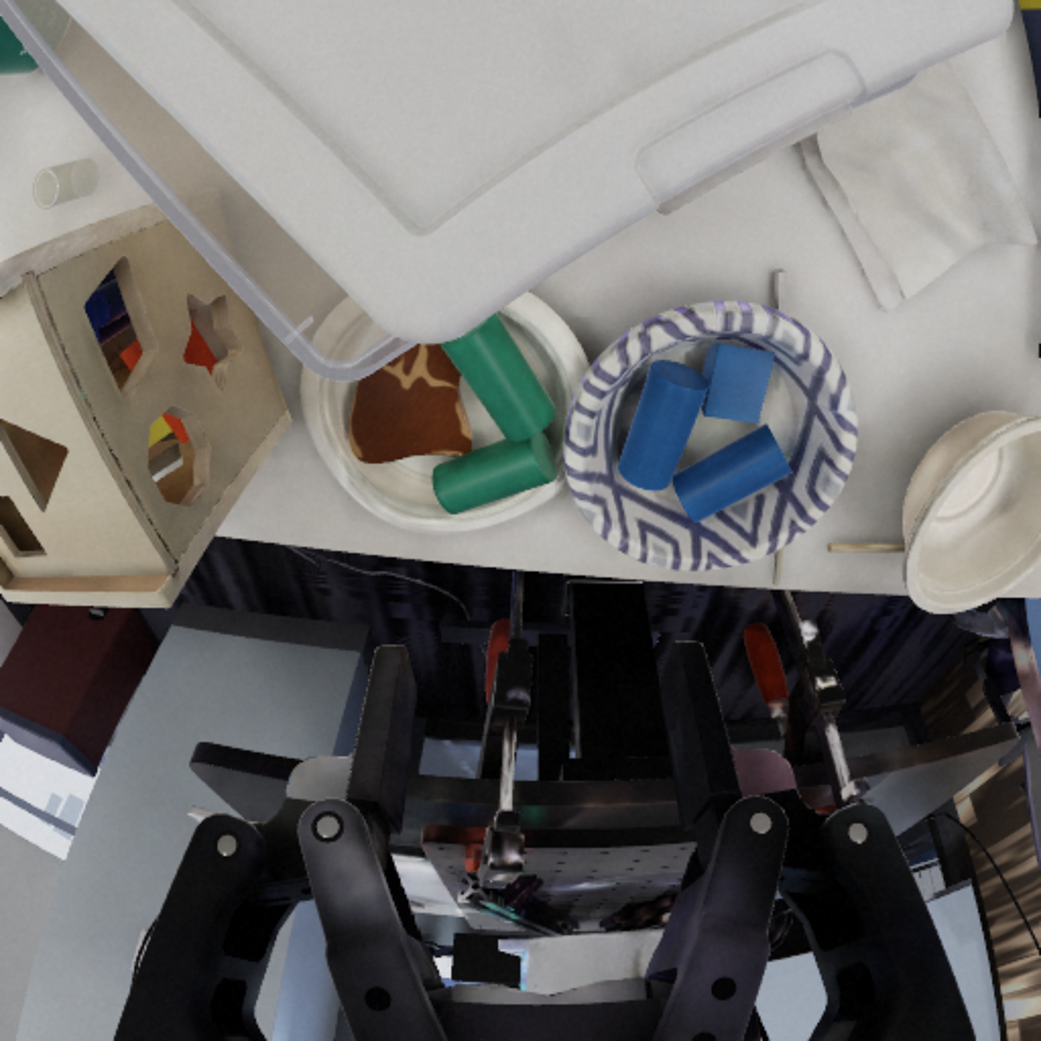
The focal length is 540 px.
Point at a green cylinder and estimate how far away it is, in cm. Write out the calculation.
Location: (466, 478)
Endpoints: (433, 491), (552, 452)
Apparent span = √((552 - 433)² + (491 - 452)²) = 125 px
Real span ≈ 6.6 cm
Depth = focal length × real span / apparent span = 540 × 6.6 / 125 = 28.5 cm
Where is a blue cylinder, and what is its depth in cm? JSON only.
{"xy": [680, 385], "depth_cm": 22.7}
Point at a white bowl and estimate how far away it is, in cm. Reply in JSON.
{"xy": [997, 509], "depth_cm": 28.1}
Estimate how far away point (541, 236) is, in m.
0.106
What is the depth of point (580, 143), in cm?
9.2
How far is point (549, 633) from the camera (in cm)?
143.9
